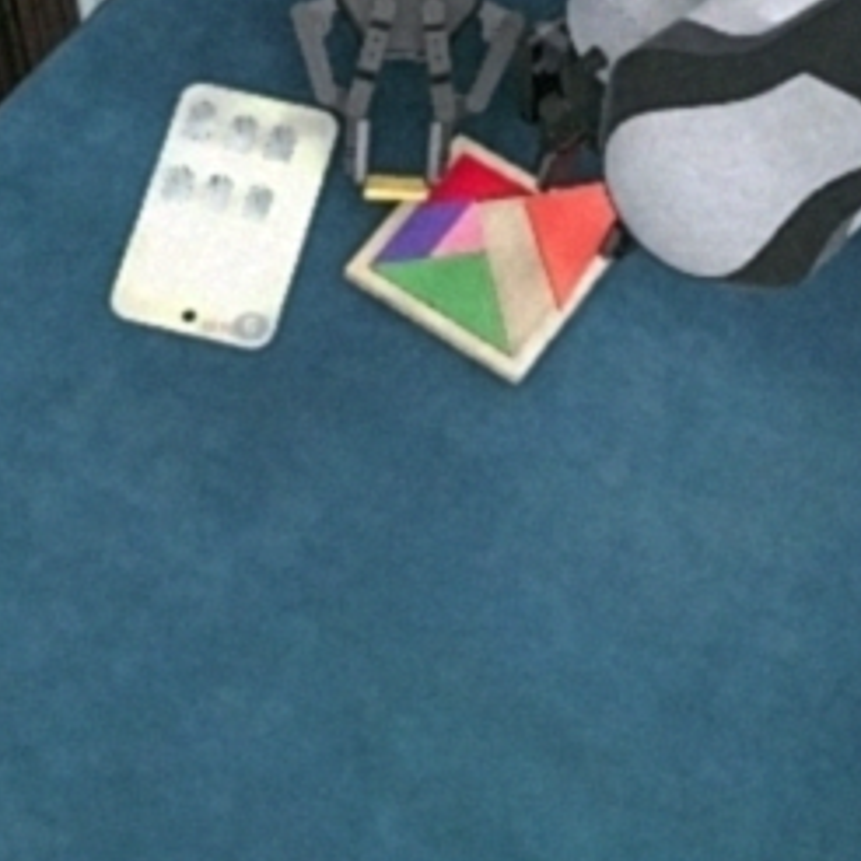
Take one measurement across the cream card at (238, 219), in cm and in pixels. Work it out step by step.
Real size ~ 10.1 cm
Opposite edges: (147, 190), (303, 240)
Apparent size = sqrt((303 - 147)**2 + (240 - 190)**2) = 164 px
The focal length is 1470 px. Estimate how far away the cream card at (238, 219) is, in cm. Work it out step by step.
Depth = focal length * real size / apparent size = 1470 * 10.1 / 164 = 90.5 cm
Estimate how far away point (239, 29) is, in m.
0.939
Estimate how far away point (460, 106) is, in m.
0.850
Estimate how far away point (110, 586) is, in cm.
79.1
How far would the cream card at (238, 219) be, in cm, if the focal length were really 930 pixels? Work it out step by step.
Depth = focal length * real size / apparent size = 930 * 10.1 / 164 = 57.3 cm
